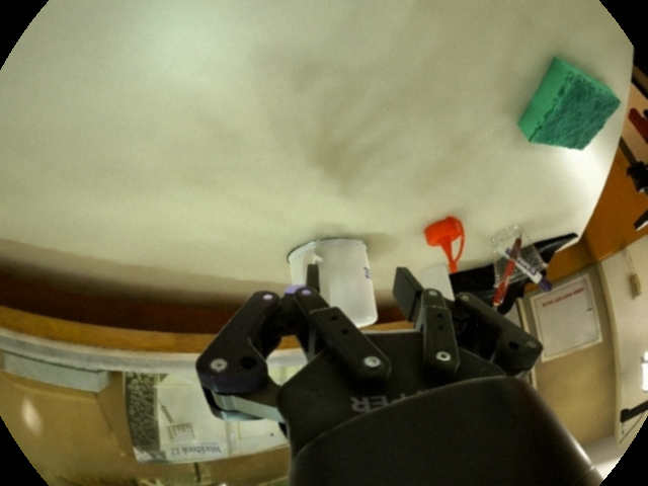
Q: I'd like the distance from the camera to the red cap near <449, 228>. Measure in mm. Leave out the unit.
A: 246
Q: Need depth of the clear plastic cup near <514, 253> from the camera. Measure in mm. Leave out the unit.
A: 281
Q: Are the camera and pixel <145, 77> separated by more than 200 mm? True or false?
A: false
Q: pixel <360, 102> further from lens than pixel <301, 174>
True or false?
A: false
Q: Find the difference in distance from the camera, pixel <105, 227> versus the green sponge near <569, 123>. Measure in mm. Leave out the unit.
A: 74
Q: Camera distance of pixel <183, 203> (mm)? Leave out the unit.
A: 166
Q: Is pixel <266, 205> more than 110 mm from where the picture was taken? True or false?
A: true
